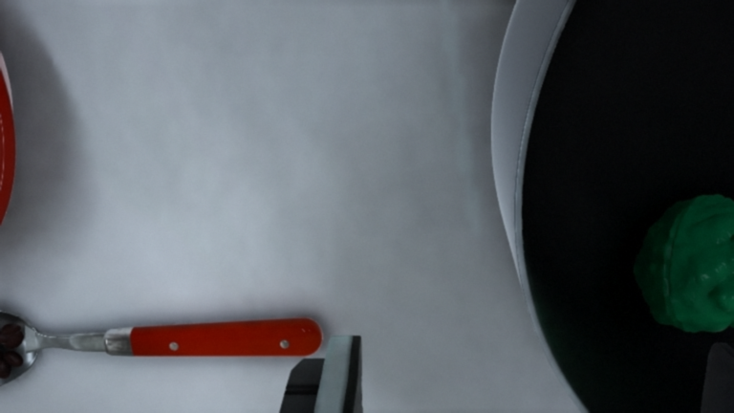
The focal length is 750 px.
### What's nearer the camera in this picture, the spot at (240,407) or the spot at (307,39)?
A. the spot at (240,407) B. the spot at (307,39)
B. the spot at (307,39)

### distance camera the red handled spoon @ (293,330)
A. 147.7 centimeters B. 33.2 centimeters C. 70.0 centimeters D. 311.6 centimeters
B. 33.2 centimeters

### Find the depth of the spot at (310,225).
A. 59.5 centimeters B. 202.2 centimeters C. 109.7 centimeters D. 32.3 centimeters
D. 32.3 centimeters

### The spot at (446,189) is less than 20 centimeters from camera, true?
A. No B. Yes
A. No

